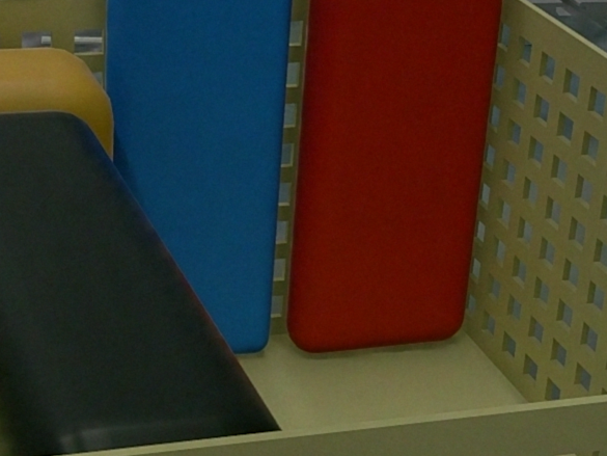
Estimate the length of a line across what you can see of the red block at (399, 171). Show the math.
True size ~ 5.4 cm
Edge pixels: (296, 164), (481, 178)
Size in the image = sqrt((481 - 296)**2 + (178 - 164)**2) = 186 px
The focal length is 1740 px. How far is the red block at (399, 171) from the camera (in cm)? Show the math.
Depth = focal length * true size / size in the image = 1740 * 5.4 / 186 = 50.5 cm
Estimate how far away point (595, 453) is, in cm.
27.8
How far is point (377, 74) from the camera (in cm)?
46.8
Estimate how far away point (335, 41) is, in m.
0.461
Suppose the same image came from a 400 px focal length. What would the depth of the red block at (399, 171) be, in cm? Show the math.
Depth = focal length * true size / size in the image = 400 * 5.4 / 186 = 11.6 cm
